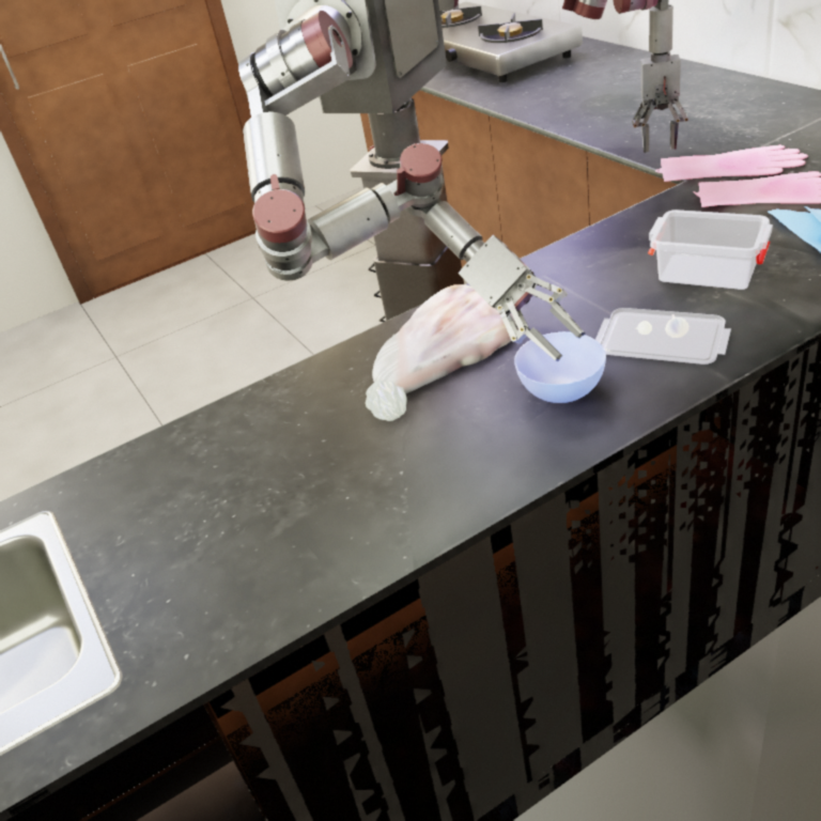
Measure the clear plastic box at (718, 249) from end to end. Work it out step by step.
Real size ≈ 21.3 cm
Edge pixels: (650, 245), (766, 253)
Apparent size = √((766 − 650)² + (253 − 245)²) = 116 px
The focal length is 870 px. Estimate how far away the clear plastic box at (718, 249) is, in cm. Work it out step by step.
Depth = focal length × real size ÷ apparent size = 870 × 21.3 ÷ 116 = 159.8 cm
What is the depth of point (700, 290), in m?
1.674
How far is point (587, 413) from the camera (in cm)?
144.4
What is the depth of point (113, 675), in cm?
117.4
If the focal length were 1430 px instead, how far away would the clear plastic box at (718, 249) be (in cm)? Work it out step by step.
Depth = focal length × real size ÷ apparent size = 1430 × 21.3 ÷ 116 = 262.6 cm
